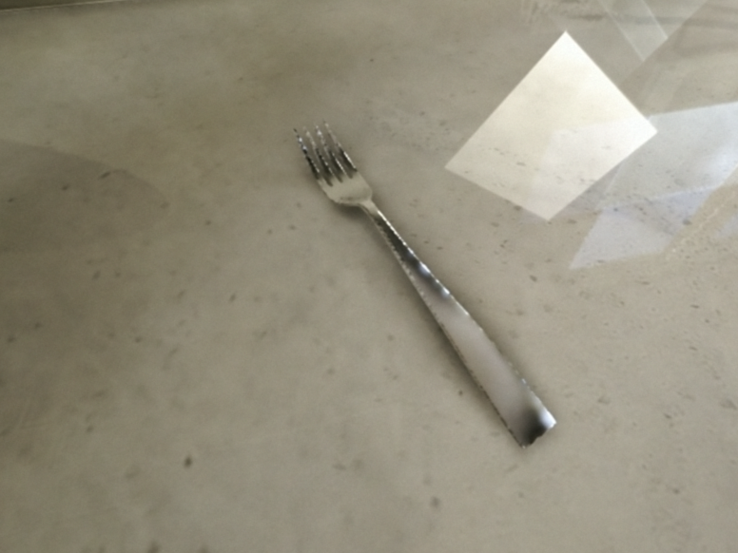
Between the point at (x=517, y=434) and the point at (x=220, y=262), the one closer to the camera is the point at (x=517, y=434).
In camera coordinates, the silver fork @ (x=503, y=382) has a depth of 132 millimeters.
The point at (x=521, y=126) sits 224 millimeters from the camera.
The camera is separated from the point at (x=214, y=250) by 184 millimeters.
